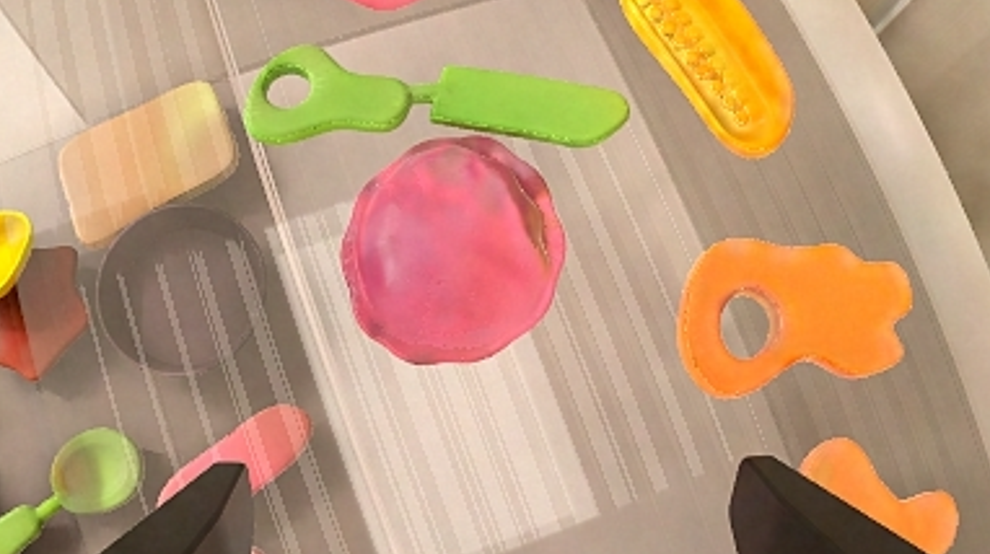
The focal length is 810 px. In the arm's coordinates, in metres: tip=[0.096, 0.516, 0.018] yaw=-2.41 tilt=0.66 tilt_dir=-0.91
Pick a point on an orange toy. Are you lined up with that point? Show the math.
Orange toy: at (848, 340)
Spot straight below the gripper: (450, 494)
Error right in the image: about 0.101 m
Error up in the image: about 0.035 m
Image right, in the arm's axes = (cos(yaw), sin(yaw)) = (cos(-2.41), sin(-2.41)) = (-0.744, -0.668)
Image up, in the arm's axes = (-sin(yaw), cos(yaw)) = (0.668, -0.744)
Move = error right * image right + error up * image up = 0.101 * (-0.744, -0.668) + 0.035 * (0.668, -0.744) = (-0.052, -0.094) m
Goal = tip + move = (0.096, 0.516) + (-0.052, -0.094) = (0.044, 0.422) m
Length of the move = sqrt((-0.052)^2 + (-0.094)^2) = 0.107 m
Lined up (within 0.02 m)? 0.107 >= 0.02, so no
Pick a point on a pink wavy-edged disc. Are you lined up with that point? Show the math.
Pink wavy-edged disc: at (491, 249)
Spot straight below the gripper: (450, 494)
Error right in the image: about 0.008 m
Error up in the image: about 0.054 m
Image right, in the arm's axes = (cos(yaw), sin(yaw)) = (cos(-2.41), sin(-2.41)) = (-0.744, -0.668)
Image up, in the arm's axes = (-sin(yaw), cos(yaw)) = (0.668, -0.744)
Move = error right * image right + error up * image up = 0.008 * (-0.744, -0.668) + 0.054 * (0.668, -0.744) = (0.030, -0.046) m
Goal = tip + move = (0.096, 0.516) + (0.030, -0.046) = (0.126, 0.470) m
Length of the move = sqrt(0.030^2 + (-0.046)^2) = 0.055 m
Lined up (within 0.02 m)? 0.055 >= 0.02, so no
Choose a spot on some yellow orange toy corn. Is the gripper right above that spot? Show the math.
Yellow orange toy corn: at (706, 53)
Spot straight below the gripper: (450, 494)
Error right in the image: about 0.071 m
Error up in the image: about 0.116 m
Image right, in the arm's axes = (cos(yaw), sin(yaw)) = (cos(-2.41), sin(-2.41)) = (-0.744, -0.668)
Image up, in the arm's axes = (-sin(yaw), cos(yaw)) = (0.668, -0.744)
Move = error right * image right + error up * image up = 0.071 * (-0.744, -0.668) + 0.116 * (0.668, -0.744) = (0.025, -0.134) m
Goal = tip + move = (0.096, 0.516) + (0.025, -0.134) = (0.121, 0.382) m
Length of the move = sqrt(0.025^2 + (-0.134)^2) = 0.136 m
Lined up (within 0.02 m)? 0.136 >= 0.02, so no
